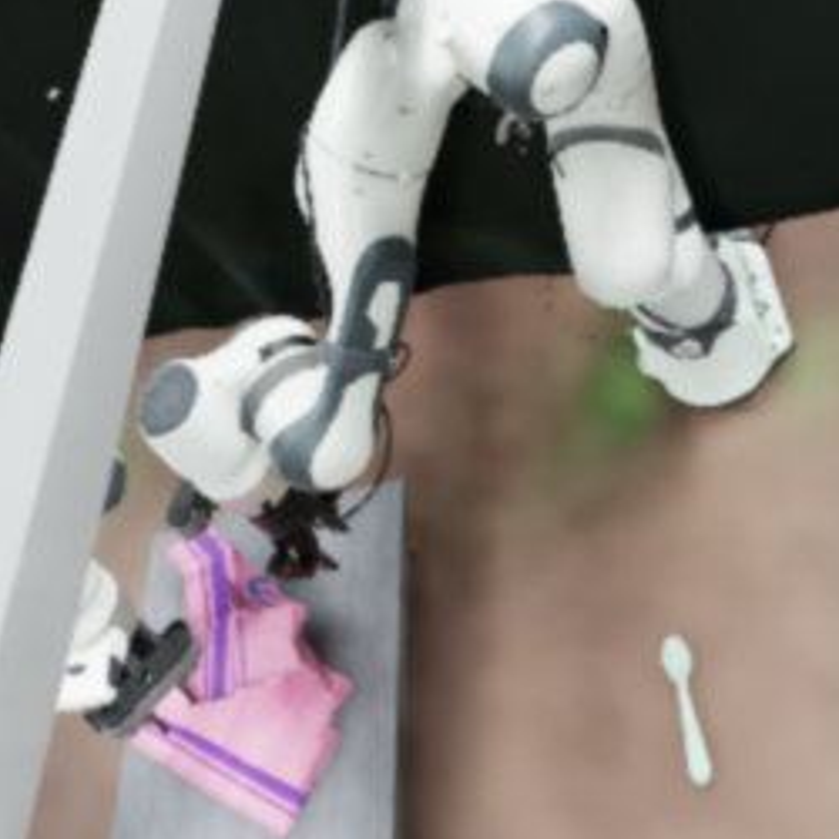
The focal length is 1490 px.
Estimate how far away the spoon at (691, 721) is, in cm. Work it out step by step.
Physical size ≈ 15.5 cm
Endpoints: (671, 637), (706, 781)
Apparent size = √((706 − 671)² + (781 − 637)²) = 148 px
Distance from the camera = focal length × physical size ÷ apparent size = 1490 × 15.5 ÷ 148 = 156.0 cm
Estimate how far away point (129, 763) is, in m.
1.734
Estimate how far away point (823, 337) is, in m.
1.753
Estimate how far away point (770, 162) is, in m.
1.791
